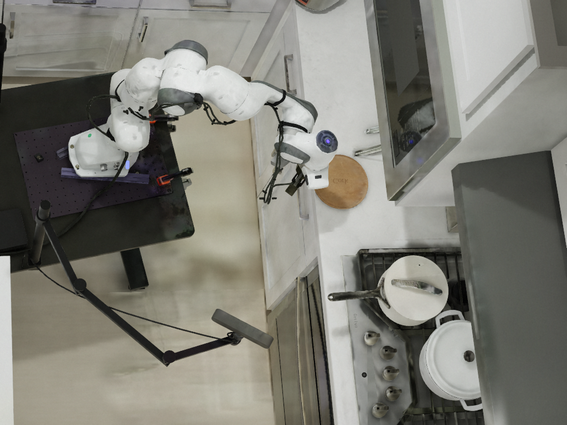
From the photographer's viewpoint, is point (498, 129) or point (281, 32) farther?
point (281, 32)

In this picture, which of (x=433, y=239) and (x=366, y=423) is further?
(x=433, y=239)

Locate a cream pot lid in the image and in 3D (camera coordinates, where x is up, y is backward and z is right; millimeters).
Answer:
(422, 277), at (-198, -3788, 423)

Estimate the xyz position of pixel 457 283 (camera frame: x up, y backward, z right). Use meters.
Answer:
(-0.226, -3.968, 0.554)

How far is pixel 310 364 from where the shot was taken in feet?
13.327

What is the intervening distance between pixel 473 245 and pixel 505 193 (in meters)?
0.155

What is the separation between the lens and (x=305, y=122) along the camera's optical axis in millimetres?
3604

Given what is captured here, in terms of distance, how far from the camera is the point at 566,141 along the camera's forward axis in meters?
3.037

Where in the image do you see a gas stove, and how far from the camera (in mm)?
(372, 255), 3899 mm

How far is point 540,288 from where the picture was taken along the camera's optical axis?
3.044 meters

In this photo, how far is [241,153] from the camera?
16.348ft

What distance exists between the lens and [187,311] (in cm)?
472.4

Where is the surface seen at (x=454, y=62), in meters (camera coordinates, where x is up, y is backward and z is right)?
(0.361, -3.009, 0.413)

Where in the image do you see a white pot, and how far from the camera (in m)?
(422, 367), 3.760 m

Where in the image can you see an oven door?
[288, 357]

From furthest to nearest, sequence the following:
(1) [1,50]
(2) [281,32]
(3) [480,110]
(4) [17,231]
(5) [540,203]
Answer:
(2) [281,32], (4) [17,231], (1) [1,50], (5) [540,203], (3) [480,110]

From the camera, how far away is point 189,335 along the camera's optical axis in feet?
15.408

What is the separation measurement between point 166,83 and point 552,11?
1.169 meters

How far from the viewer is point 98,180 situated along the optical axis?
4.006 metres

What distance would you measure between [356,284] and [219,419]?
3.331ft

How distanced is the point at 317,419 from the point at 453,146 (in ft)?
4.189
